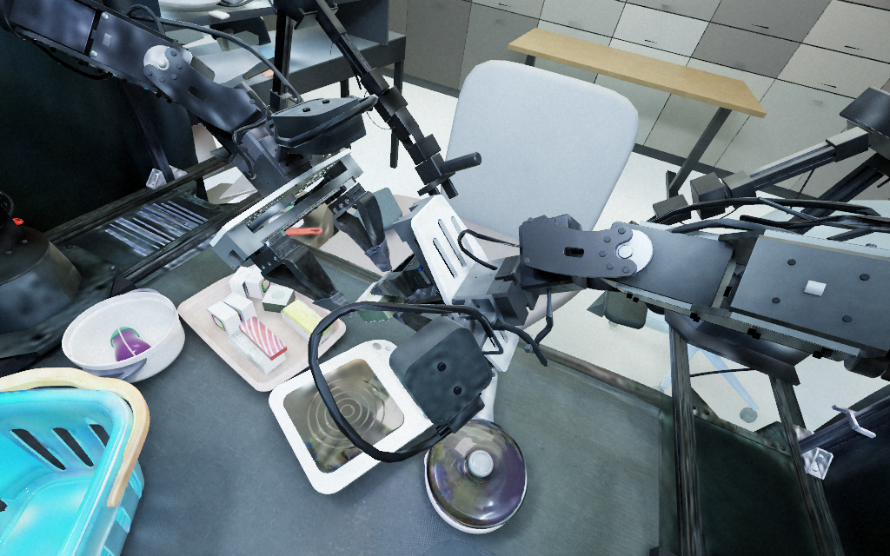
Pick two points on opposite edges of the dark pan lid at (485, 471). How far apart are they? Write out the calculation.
True size ≈ 11.6 cm
Opposite edges: (438, 505), (519, 448)
Apparent size = √((519 − 438)² + (505 − 448)²) = 99 px
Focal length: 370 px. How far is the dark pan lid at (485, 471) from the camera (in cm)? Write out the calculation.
Distance = focal length × true size ÷ apparent size = 370 × 11.6 ÷ 99 = 43.4 cm
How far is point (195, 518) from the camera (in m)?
0.392
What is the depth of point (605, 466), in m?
0.494
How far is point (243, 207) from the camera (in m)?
0.738
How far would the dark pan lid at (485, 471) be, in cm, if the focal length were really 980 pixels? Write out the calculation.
Distance = focal length × true size ÷ apparent size = 980 × 11.6 ÷ 99 = 114.8 cm
